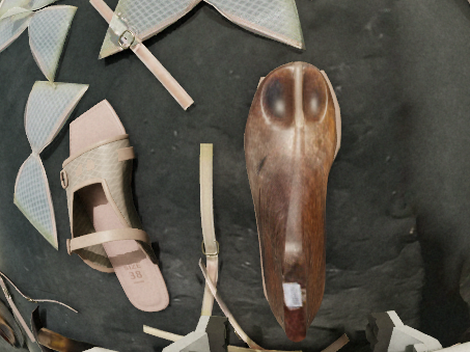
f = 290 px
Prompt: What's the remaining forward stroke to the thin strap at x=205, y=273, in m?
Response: 0.141 m

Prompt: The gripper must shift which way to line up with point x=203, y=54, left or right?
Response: left

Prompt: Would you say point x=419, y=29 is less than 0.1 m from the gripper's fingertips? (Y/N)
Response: N

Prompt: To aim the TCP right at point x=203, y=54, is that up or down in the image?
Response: up

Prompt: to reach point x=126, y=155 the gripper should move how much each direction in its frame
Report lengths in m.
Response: 0.163 m to the left, 0.085 m up, 0.135 m forward

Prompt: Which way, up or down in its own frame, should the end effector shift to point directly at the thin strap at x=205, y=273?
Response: down

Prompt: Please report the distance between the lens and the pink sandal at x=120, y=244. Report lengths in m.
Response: 0.292 m

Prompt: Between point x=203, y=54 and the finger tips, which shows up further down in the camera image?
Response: the finger tips

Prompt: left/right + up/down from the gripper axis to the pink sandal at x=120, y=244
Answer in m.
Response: 0.188 m to the left, 0.016 m down

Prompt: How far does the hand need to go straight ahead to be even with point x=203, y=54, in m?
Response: 0.153 m

